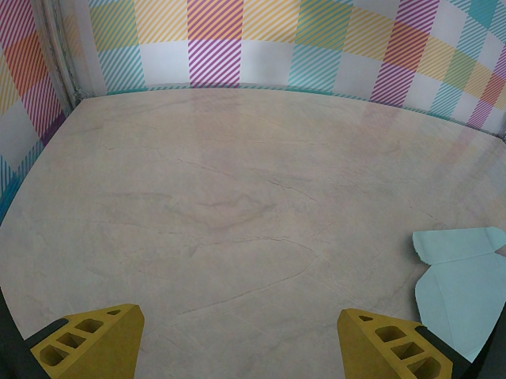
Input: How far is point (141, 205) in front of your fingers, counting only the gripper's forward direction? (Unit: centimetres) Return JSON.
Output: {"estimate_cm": 11.9}
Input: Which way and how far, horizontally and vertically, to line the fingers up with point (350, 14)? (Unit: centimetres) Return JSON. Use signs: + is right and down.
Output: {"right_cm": 16.7, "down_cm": -25.0}
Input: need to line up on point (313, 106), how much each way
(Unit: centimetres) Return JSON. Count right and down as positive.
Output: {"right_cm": 10.1, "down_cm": -8.3}
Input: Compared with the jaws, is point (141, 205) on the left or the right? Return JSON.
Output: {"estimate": "left"}
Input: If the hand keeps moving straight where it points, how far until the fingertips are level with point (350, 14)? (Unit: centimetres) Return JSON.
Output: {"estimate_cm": 30.9}
